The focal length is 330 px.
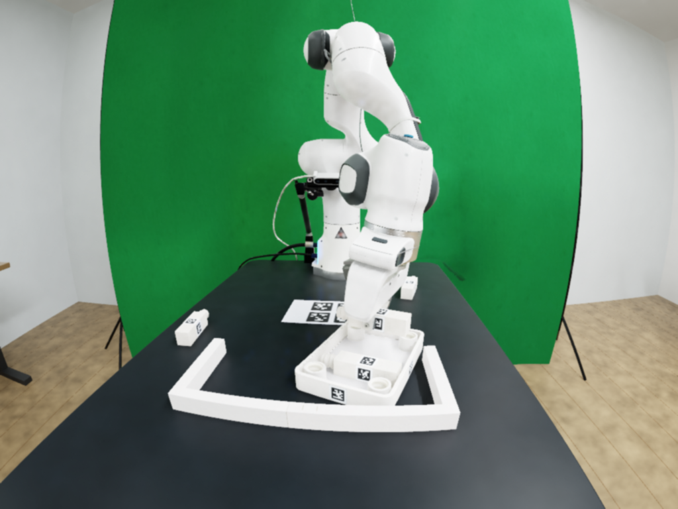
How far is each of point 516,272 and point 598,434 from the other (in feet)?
3.090

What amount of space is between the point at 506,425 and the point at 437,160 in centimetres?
127.3

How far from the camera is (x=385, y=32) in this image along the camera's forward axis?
4.199ft

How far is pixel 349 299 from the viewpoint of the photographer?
0.429 meters

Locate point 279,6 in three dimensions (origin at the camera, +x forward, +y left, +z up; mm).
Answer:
(1235, 287, 1183)

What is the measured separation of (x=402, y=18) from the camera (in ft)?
4.114

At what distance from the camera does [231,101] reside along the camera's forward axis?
1361 mm

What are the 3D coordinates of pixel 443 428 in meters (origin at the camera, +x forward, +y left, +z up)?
(0.360, -0.133, -0.220)

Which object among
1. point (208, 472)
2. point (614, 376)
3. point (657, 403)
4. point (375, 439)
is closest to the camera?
point (208, 472)

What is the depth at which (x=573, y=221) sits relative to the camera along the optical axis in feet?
4.650

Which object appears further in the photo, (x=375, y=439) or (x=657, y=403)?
(x=657, y=403)

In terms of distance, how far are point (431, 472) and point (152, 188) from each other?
1.662 meters

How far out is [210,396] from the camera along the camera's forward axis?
0.384 m

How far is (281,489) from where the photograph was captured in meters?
0.277

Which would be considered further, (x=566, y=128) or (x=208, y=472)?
(x=566, y=128)

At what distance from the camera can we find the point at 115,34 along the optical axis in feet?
3.889

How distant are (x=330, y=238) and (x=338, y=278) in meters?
0.119
